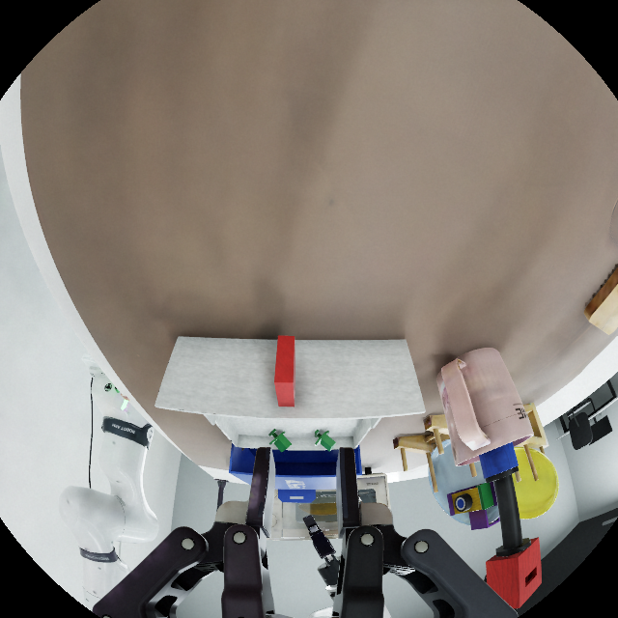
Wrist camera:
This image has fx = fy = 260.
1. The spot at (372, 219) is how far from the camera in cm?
Approx. 12 cm.
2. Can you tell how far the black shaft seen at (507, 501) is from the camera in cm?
Approx. 13 cm.
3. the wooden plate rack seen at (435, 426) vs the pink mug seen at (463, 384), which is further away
The wooden plate rack.
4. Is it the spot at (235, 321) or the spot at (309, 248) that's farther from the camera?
The spot at (235, 321).
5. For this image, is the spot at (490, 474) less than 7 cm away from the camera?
No.
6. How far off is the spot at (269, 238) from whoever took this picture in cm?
Approx. 13 cm.
